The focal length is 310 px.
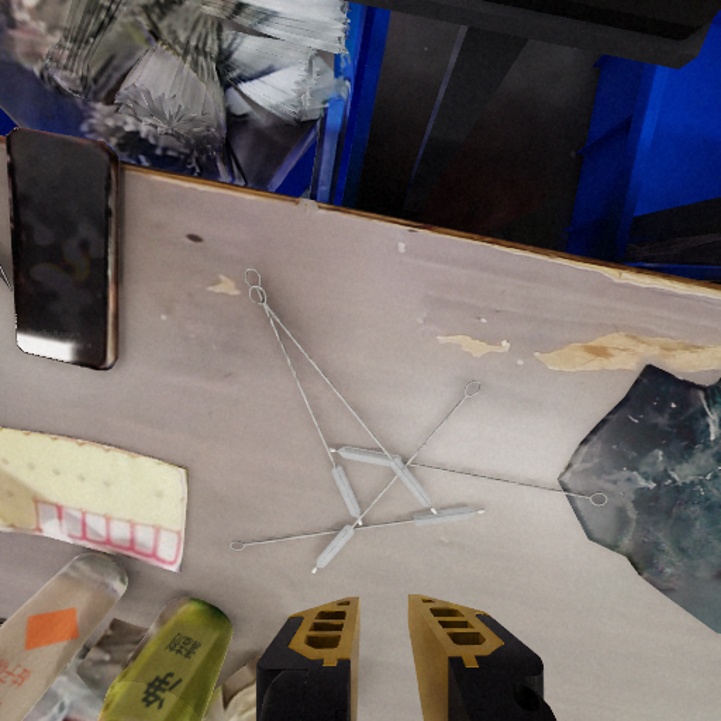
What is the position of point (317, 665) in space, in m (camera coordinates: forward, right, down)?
(0.083, -0.011, 0.081)

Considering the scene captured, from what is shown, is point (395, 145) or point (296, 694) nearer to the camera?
point (296, 694)

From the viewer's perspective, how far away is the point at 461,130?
13.93 inches

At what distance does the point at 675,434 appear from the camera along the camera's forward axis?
249 mm

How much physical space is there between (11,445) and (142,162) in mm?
294

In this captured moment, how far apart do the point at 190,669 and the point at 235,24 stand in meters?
0.572

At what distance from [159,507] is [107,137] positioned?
354mm

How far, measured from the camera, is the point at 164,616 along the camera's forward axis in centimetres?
30.9

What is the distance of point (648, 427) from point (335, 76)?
43.7 centimetres

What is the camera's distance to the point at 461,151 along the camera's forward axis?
2.595 feet

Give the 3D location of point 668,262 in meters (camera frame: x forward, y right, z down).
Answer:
(0.727, 0.710, -0.226)

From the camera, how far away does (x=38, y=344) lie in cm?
25.0

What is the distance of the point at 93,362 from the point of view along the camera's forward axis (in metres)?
0.252

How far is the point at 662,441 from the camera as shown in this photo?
0.825 ft

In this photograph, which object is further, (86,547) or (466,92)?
(86,547)

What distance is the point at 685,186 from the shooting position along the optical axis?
778 millimetres

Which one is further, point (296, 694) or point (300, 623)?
point (300, 623)
